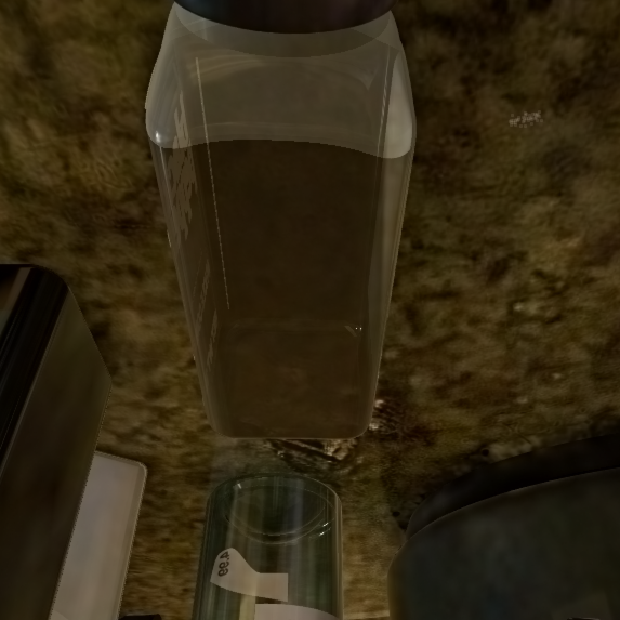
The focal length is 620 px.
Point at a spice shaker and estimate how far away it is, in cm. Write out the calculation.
Position in the image: (324, 227)
Edges: (165, 218), (402, 228)
Apparent size = √((402 − 165)² + (228 − 218)²) = 237 px
Physical size ≈ 5.2 cm
Depth = focal length × physical size ÷ apparent size = 620 × 5.2 ÷ 237 = 13.6 cm
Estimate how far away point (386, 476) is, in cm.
33.7
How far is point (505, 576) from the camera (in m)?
0.263
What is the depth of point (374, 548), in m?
0.412
